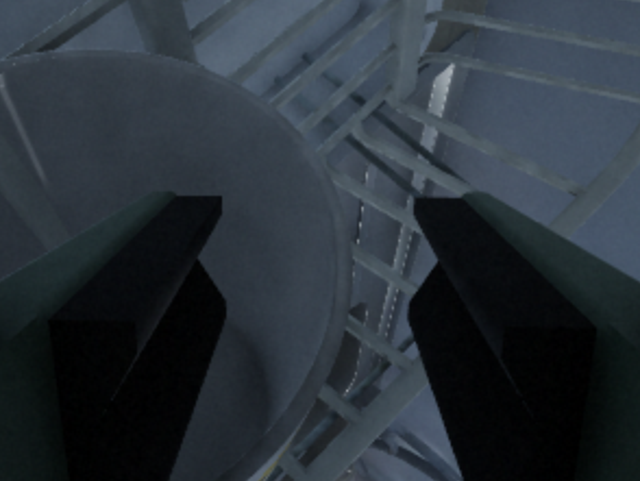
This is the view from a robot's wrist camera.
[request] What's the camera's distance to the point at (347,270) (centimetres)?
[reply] ~9.0 centimetres
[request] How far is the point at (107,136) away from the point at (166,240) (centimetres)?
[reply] ~5.9 centimetres
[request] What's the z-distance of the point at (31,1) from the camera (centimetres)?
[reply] ~16.3 centimetres
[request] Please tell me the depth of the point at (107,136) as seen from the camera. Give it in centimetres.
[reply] ~12.4 centimetres
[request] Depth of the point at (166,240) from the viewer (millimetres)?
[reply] ~74 millimetres
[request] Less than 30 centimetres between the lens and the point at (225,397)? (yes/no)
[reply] yes
